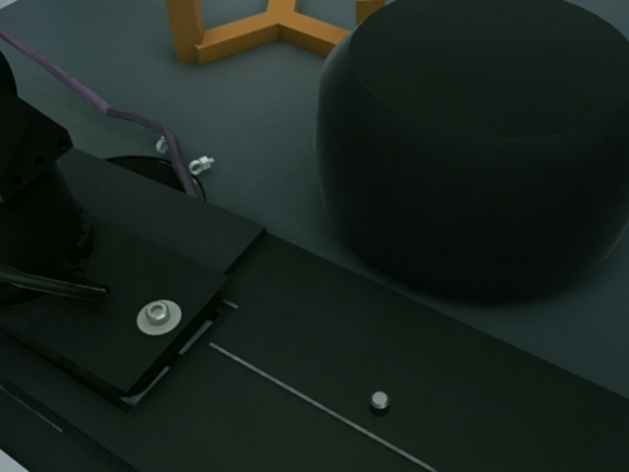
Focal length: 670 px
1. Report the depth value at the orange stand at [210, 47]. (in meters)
0.477 metres
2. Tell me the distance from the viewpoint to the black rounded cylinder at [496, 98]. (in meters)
0.282 metres
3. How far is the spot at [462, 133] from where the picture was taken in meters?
0.269 metres
